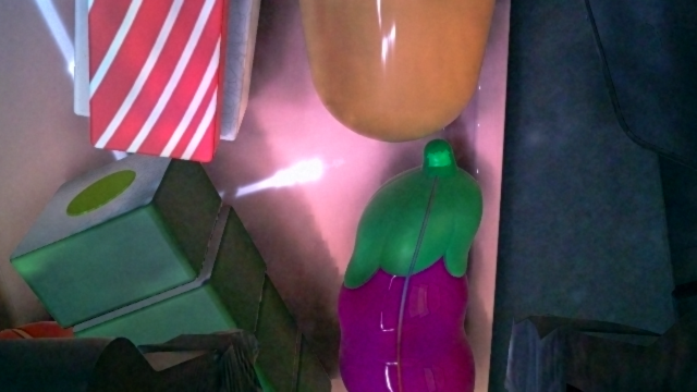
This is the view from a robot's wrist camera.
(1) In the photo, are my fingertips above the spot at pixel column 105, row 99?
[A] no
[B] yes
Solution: A
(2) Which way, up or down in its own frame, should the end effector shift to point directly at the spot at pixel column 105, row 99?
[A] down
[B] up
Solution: B
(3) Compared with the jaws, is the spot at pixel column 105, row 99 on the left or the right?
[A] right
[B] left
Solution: B
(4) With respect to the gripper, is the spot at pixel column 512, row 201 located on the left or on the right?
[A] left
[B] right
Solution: B
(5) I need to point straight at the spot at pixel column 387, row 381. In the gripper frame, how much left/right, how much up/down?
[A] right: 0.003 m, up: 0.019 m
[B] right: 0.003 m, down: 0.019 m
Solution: B
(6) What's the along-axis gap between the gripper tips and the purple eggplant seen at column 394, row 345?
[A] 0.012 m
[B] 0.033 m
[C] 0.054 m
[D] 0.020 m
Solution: B
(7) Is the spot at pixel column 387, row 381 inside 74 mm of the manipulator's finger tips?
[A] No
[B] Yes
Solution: B
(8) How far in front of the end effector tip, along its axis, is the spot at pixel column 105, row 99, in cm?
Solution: 0.7 cm.
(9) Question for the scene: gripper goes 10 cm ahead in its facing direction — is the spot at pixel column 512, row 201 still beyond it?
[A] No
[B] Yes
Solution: A
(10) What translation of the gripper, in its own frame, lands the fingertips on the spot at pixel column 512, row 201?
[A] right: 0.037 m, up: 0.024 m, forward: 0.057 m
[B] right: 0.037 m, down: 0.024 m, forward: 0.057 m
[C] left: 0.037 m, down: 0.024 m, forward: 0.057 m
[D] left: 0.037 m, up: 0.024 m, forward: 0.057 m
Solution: A
